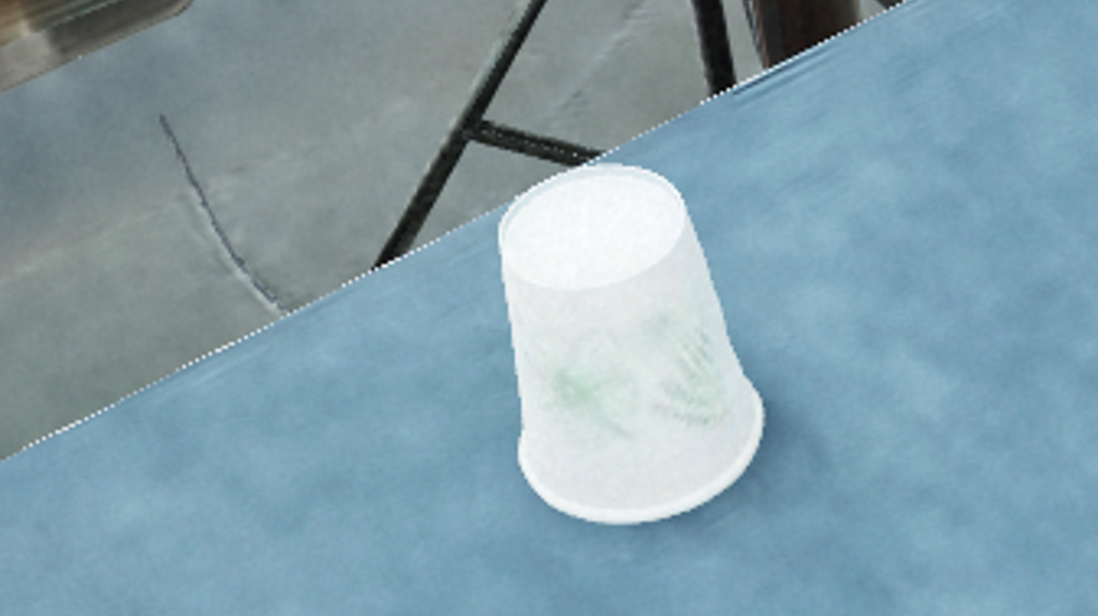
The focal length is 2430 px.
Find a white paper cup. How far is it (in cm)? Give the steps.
Pixel: (640, 415)
Opposite edges: (616, 166), (648, 521)
Span in the image = sqrt((648 - 616)^2 + (521 - 166)^2) = 356 px
True span ≈ 10.4 cm
Distance from the camera = focal length * true span / span in the image = 2430 * 10.4 / 356 = 71.0 cm
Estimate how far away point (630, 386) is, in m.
0.689
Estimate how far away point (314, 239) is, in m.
2.085
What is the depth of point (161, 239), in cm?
210.8
